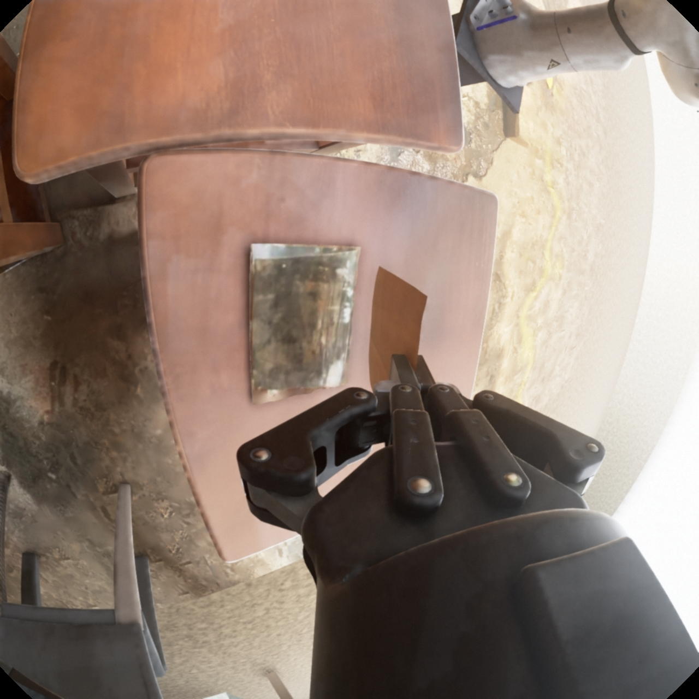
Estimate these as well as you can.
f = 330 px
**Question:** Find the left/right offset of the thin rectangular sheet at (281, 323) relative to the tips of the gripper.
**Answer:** 83 mm left.

